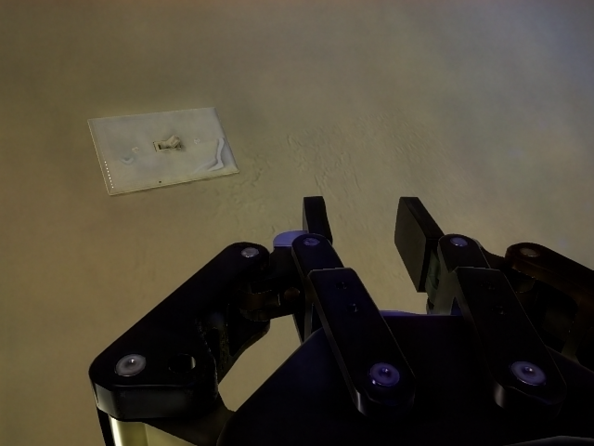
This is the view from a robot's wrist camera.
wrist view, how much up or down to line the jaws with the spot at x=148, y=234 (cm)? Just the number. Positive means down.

10

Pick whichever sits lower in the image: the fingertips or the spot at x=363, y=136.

the fingertips

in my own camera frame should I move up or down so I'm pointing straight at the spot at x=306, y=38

up

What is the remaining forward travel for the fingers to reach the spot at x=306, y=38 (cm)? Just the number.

44

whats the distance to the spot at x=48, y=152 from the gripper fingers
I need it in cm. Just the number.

32

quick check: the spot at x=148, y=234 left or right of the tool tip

left

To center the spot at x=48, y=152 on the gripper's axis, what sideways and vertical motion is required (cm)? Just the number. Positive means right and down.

-24, 3

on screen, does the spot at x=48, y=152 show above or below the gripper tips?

above

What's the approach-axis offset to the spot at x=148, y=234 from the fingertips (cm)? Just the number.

19

